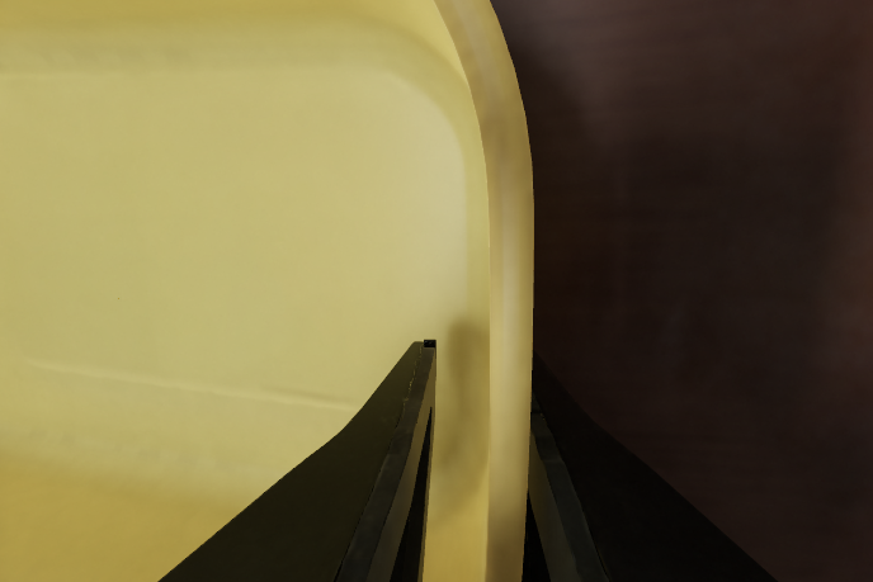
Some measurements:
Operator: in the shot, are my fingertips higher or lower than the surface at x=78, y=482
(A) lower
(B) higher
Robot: (B) higher
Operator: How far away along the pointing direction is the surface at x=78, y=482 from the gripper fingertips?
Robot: 12 millimetres
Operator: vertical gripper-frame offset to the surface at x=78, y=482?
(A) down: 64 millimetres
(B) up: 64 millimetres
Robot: (A) down: 64 millimetres
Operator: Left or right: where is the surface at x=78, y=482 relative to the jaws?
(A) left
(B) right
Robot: (A) left
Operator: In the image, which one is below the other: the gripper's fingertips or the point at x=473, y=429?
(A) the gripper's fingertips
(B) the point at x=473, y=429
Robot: (B) the point at x=473, y=429
